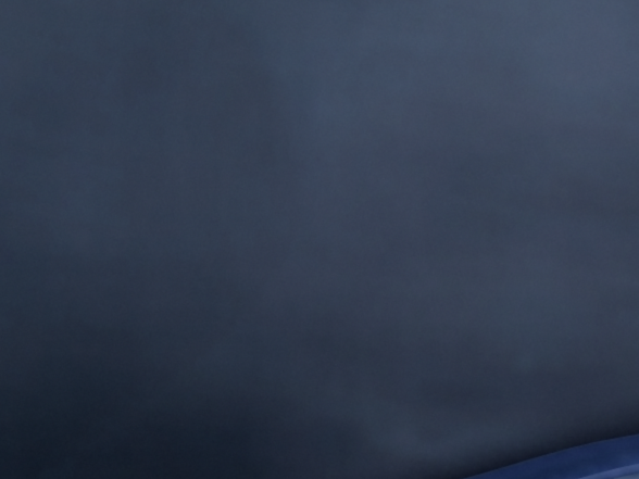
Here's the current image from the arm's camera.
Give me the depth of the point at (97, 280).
12.6 cm
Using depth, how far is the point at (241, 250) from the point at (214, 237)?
0.4 cm
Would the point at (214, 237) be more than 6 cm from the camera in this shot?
yes
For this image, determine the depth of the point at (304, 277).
12.5 cm
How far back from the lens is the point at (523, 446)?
12.5 cm
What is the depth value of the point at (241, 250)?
12.5 cm
